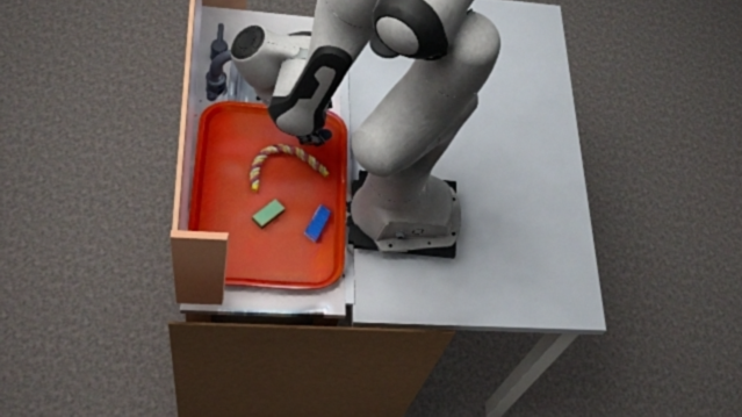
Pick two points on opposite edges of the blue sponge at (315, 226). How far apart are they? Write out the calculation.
Real span ≈ 7.3 cm
Edges: (309, 239), (325, 207)
Apparent span = √((325 - 309)² + (239 - 207)²) = 36 px
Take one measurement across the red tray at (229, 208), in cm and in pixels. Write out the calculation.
Real span ≈ 30.0 cm
Edges: (191, 190), (345, 201)
Apparent span = √((345 - 191)² + (201 - 190)²) = 154 px
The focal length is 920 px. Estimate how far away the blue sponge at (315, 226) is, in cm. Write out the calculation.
Distance from the camera = focal length × real span / apparent span = 920 × 7.3 / 36 = 186.6 cm
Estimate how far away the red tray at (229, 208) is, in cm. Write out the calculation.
Distance from the camera = focal length × real span / apparent span = 920 × 30.0 / 154 = 179.2 cm
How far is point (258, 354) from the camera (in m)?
1.86
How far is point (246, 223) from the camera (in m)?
1.80
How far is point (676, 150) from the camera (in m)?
3.09
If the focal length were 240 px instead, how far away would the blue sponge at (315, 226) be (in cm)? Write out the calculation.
Distance from the camera = focal length × real span / apparent span = 240 × 7.3 / 36 = 48.7 cm
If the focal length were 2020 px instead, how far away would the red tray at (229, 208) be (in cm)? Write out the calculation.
Distance from the camera = focal length × real span / apparent span = 2020 × 30.0 / 154 = 393.5 cm
